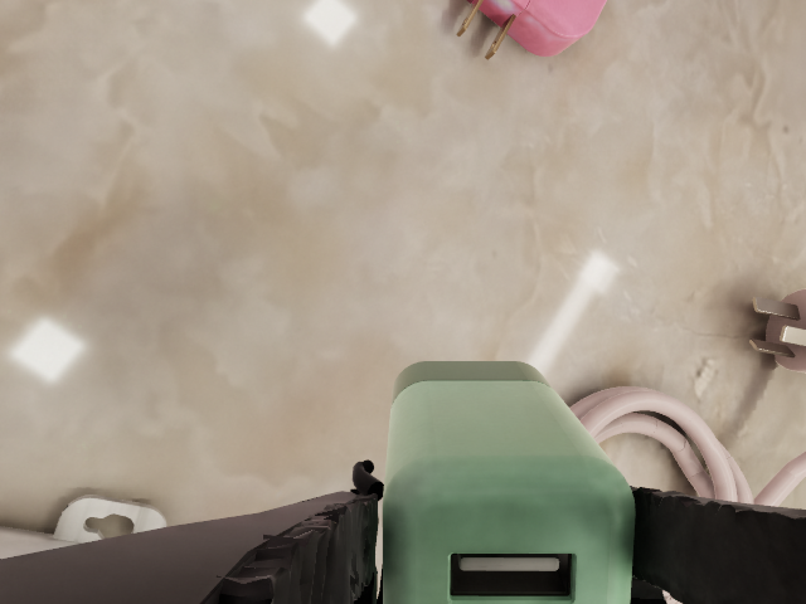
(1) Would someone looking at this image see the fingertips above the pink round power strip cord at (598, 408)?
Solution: No.
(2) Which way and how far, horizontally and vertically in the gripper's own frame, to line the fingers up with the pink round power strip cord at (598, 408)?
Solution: Right by 57mm, down by 22mm.
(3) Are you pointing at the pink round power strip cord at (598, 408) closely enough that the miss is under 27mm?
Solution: No.
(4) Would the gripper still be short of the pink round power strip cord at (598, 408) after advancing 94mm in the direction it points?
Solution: Yes.
